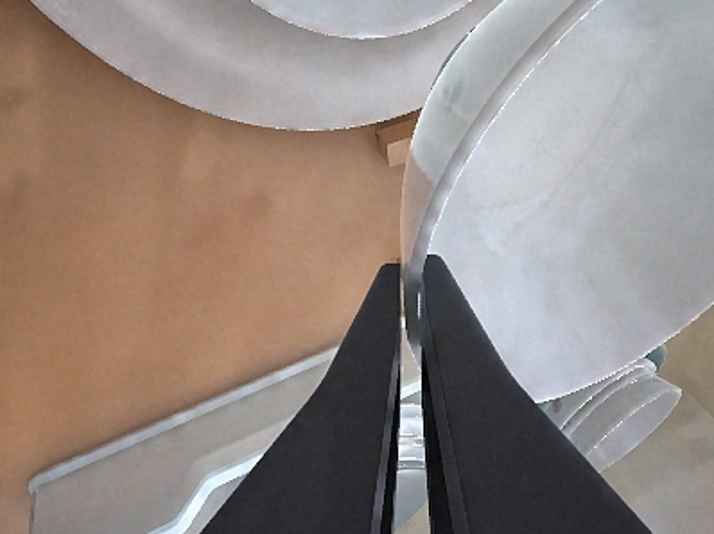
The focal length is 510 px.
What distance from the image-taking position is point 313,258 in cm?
32.6

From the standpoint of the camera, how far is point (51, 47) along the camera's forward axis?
200 mm

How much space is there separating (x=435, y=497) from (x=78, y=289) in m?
0.26

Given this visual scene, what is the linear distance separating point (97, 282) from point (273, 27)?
0.16m

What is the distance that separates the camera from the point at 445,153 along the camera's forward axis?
0.07 m

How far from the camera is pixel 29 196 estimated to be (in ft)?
0.78

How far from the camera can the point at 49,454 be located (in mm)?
358

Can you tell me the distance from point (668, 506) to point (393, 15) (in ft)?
1.85

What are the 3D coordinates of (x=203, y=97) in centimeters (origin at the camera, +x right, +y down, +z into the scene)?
(-6.1, -6.9, 20.7)

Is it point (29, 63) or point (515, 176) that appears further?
point (29, 63)

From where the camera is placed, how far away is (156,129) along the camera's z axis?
0.24 m

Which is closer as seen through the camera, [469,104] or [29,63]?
[469,104]

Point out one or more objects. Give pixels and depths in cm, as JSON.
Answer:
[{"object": "small whitish bowl", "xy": [644, 371], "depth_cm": 41.4}]

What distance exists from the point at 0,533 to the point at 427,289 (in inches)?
17.32

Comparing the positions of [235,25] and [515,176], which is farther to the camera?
[235,25]

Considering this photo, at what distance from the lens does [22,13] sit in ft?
0.62

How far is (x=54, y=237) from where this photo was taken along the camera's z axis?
0.26 meters

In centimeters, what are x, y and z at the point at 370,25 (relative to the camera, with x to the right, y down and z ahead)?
(0.5, -9.5, 19.1)
